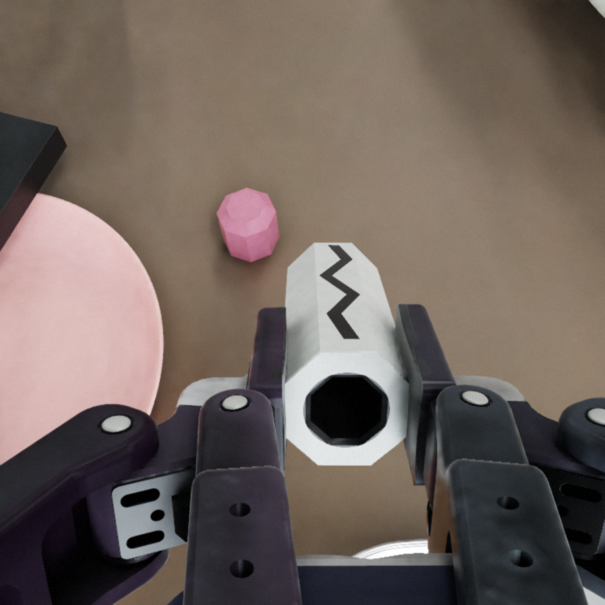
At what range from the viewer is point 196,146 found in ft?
1.27

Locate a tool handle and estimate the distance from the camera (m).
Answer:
[332, 312], 0.141 m

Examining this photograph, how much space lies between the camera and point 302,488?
0.30m

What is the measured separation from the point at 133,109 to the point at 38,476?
351 mm

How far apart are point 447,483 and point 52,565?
0.197ft

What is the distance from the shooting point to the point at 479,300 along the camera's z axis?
1.104 feet

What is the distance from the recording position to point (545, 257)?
0.35m

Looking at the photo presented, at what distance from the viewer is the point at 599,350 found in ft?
1.06

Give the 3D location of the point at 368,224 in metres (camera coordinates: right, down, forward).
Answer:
(0.036, -0.043, 0.359)

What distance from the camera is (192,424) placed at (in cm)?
10.8

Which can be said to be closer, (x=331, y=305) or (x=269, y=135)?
(x=331, y=305)

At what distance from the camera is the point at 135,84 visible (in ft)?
1.35

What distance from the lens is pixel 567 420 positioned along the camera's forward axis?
0.325 ft

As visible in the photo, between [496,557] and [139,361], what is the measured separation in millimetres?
260

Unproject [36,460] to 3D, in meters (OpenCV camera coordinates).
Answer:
(-0.037, 0.022, 0.091)

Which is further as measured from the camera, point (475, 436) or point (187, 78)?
point (187, 78)

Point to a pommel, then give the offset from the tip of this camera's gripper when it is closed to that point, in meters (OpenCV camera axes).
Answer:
(237, 217), offset (-0.041, -0.053, 0.175)

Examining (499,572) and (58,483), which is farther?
(58,483)

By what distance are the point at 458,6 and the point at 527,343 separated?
0.793 ft
